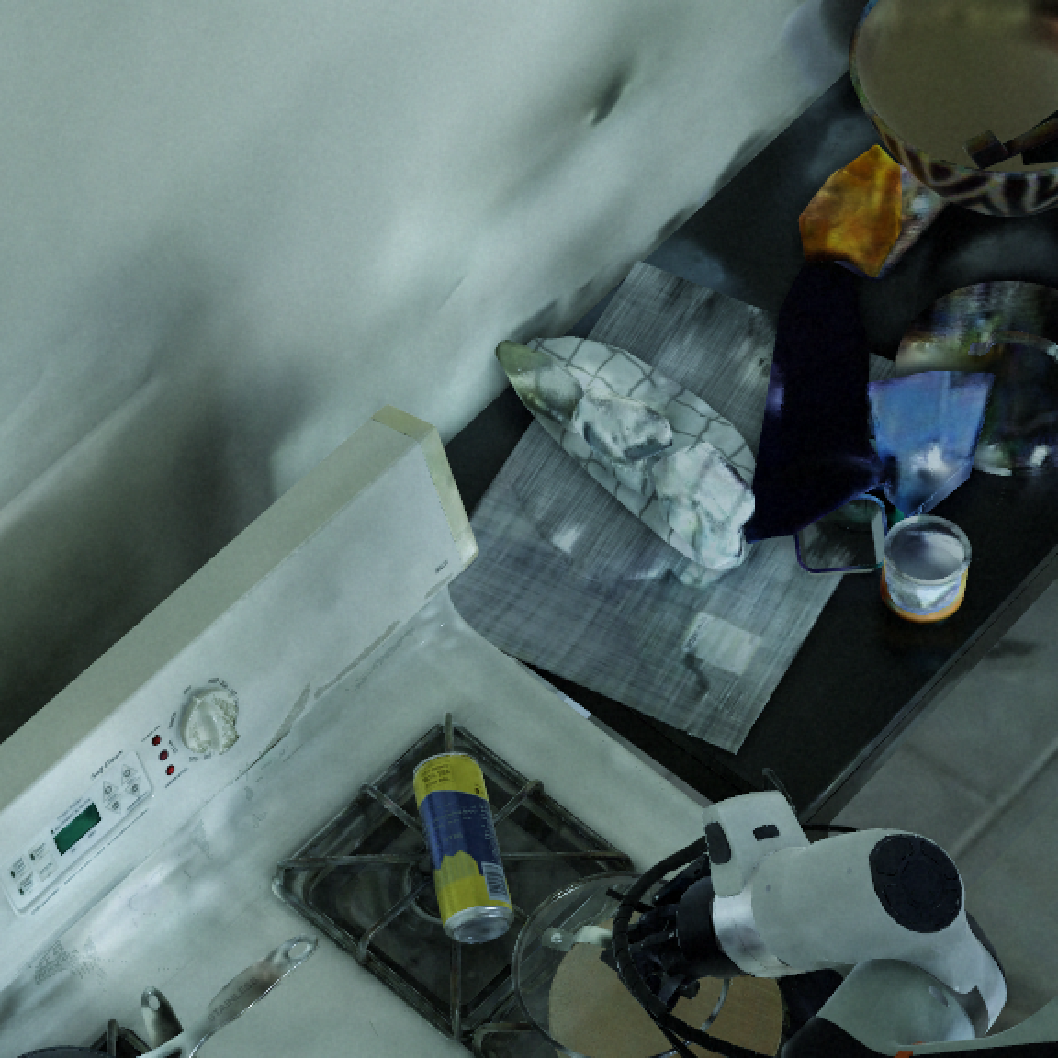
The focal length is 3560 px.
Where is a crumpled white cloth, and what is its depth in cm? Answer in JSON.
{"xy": [693, 502], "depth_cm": 323.0}
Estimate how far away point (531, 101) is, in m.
3.135
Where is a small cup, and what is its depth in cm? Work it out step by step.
Pixel: (908, 570)
Endpoints: (915, 622), (933, 516)
Apparent size = √((933 − 915)² + (622 − 516)²) = 108 px
Physical size ≈ 9.7 cm
Distance = focal length × physical size / apparent size = 3560 × 9.7 / 108 = 319.7 cm
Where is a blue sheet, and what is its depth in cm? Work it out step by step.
Pixel: (910, 423)
Endpoints: (878, 452), (980, 433)
Apparent size = √((980 − 878)² + (452 − 433)²) = 104 px
Physical size ≈ 9.4 cm
Distance = focal length × physical size / apparent size = 3560 × 9.4 / 104 = 321.8 cm
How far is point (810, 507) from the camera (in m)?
3.230
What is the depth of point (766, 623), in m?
3.214
